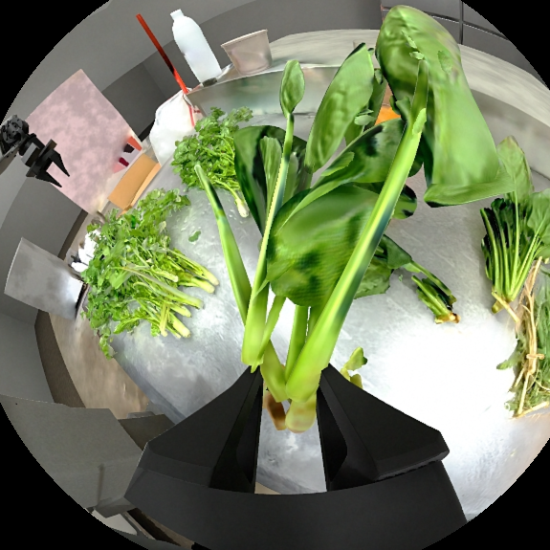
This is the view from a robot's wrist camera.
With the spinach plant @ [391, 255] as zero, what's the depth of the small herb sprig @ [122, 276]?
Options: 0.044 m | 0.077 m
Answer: 0.077 m
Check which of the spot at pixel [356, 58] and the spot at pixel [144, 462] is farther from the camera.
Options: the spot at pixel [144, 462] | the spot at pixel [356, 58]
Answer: the spot at pixel [356, 58]
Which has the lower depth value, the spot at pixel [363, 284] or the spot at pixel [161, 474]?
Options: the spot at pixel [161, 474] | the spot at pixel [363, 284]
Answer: the spot at pixel [161, 474]
